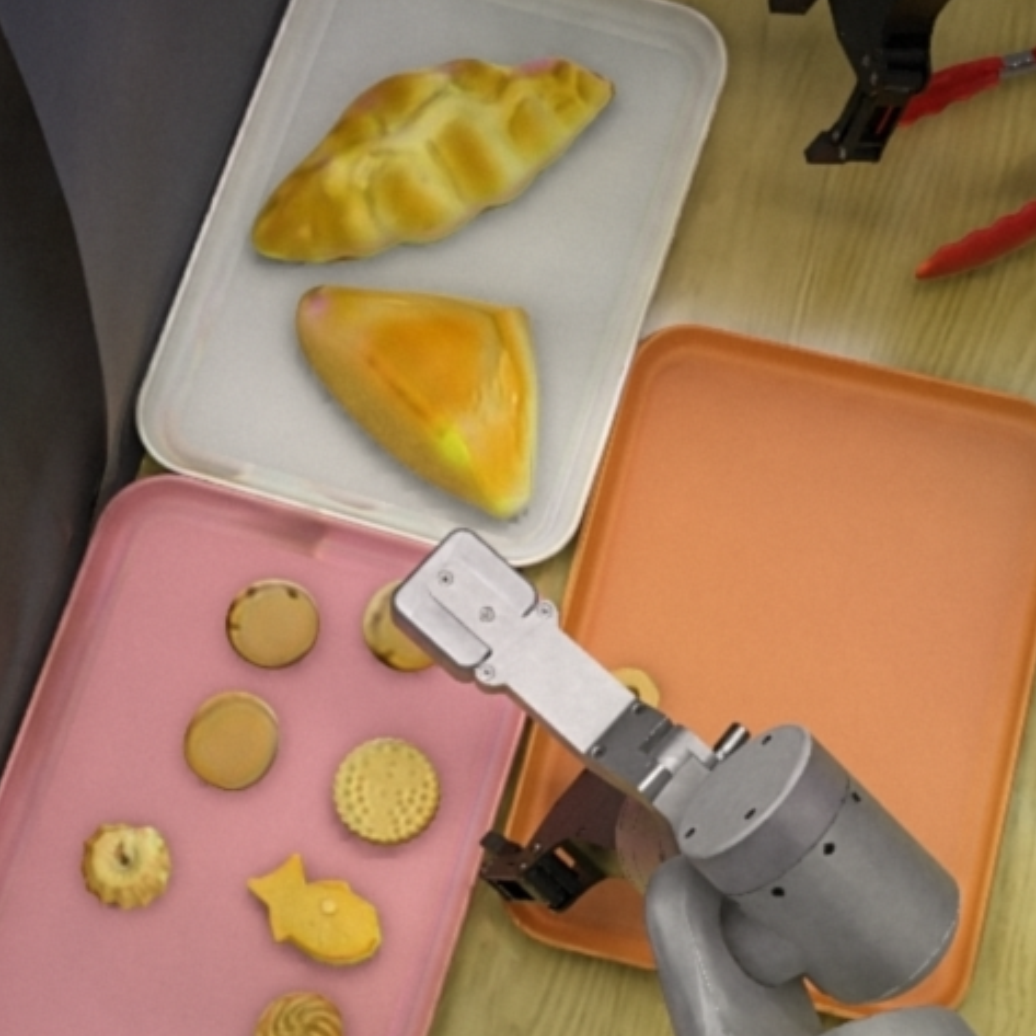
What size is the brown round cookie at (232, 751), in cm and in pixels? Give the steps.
Physical span ~ 4.5 cm
Opposite edges: (232, 692), (232, 790)
Span in the image = 790 - 692 = 98 px
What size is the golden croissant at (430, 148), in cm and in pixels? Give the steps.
Physical span ~ 18.0 cm
Opposite edges: (254, 247), (581, 65)
Span in the image = sqrt((581 - 254)**2 + (247 - 65)**2) = 374 px
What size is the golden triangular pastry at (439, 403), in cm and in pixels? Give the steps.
Physical span ~ 9.8 cm
Opposite edges: (333, 395), (540, 411)
Span in the image = sqrt((540 - 333)**2 + (411 - 395)**2) = 208 px
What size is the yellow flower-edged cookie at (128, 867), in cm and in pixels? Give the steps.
Physical span ~ 4.0 cm
Opposite edges: (81, 867), (170, 867)
Span in the image = 170 - 81 = 89 px
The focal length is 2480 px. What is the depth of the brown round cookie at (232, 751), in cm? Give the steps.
Distance = focal length * physical span / span in the image = 2480 * 4.5 / 98 = 113.9 cm
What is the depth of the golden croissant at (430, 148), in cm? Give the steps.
Distance = focal length * physical span / span in the image = 2480 * 18.0 / 374 = 119.4 cm
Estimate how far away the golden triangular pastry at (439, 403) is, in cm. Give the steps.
Distance = focal length * physical span / span in the image = 2480 * 9.8 / 208 = 116.8 cm
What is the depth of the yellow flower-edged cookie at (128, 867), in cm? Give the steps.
Distance = focal length * physical span / span in the image = 2480 * 4.0 / 89 = 111.5 cm
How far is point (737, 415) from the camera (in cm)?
117.3
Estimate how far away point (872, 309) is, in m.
1.19
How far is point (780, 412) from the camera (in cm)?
117.4
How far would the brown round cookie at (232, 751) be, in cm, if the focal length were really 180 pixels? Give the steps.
Distance = focal length * physical span / span in the image = 180 * 4.5 / 98 = 8.3 cm
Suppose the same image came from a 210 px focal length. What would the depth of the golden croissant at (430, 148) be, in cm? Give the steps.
Distance = focal length * physical span / span in the image = 210 * 18.0 / 374 = 10.1 cm
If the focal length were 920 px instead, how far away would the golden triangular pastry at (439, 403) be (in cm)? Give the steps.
Distance = focal length * physical span / span in the image = 920 * 9.8 / 208 = 43.3 cm
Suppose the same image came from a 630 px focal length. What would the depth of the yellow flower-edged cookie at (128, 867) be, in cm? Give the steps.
Distance = focal length * physical span / span in the image = 630 * 4.0 / 89 = 28.3 cm
